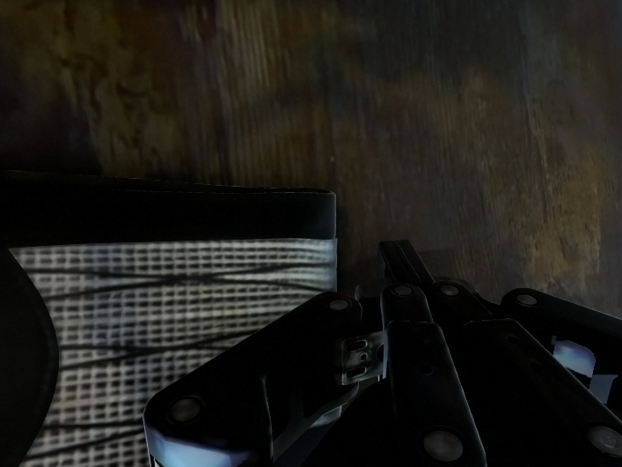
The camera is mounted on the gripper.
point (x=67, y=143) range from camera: 13.8 centimetres
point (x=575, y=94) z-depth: 23.9 centimetres
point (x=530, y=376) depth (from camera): 8.3 centimetres
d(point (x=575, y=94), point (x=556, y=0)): 4.9 centimetres
